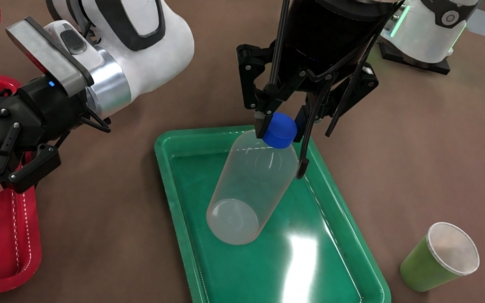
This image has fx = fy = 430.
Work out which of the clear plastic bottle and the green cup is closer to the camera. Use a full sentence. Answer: For the clear plastic bottle versus the green cup, closer to the camera is the clear plastic bottle.
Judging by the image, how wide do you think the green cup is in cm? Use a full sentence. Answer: To grasp the green cup, the gripper must open about 7.2cm.
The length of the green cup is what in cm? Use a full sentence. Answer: In the real world, the longest dimension of the green cup is about 10.5cm.
